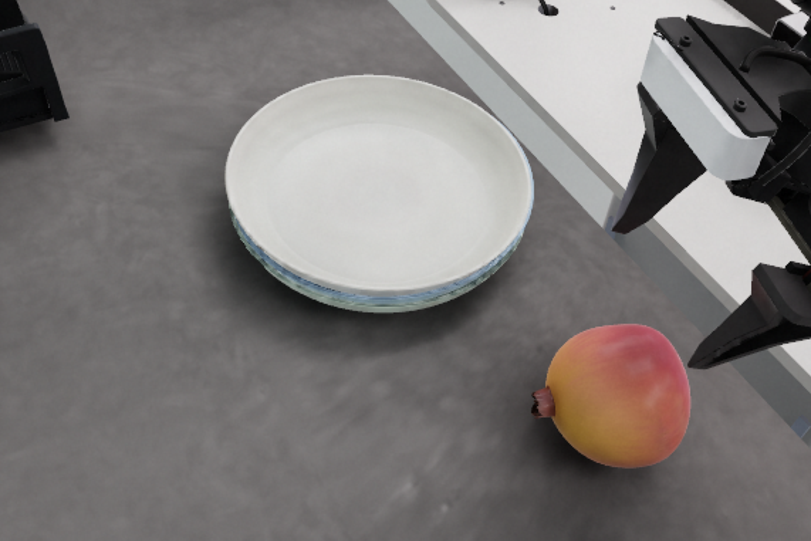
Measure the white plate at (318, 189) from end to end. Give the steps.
Real size ≈ 19.8 cm
Edges: (226, 186), (530, 186)
Apparent size = 530 - 226 = 304 px
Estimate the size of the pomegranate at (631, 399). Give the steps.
Real size ≈ 7.8 cm
Edges: (555, 353), (685, 432)
Apparent size = √((685 - 555)² + (432 - 353)²) = 152 px
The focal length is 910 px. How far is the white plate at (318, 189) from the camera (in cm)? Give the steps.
Depth = focal length · real size / apparent size = 910 · 19.8 / 304 = 59.3 cm
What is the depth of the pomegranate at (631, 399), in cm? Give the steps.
Depth = focal length · real size / apparent size = 910 · 7.8 / 152 = 46.7 cm
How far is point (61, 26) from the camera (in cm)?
73.1
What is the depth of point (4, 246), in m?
0.570
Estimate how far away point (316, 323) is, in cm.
55.4
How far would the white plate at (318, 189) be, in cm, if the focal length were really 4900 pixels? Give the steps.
Depth = focal length · real size / apparent size = 4900 · 19.8 / 304 = 319.1 cm
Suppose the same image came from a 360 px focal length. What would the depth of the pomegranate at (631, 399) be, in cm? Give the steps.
Depth = focal length · real size / apparent size = 360 · 7.8 / 152 = 18.5 cm
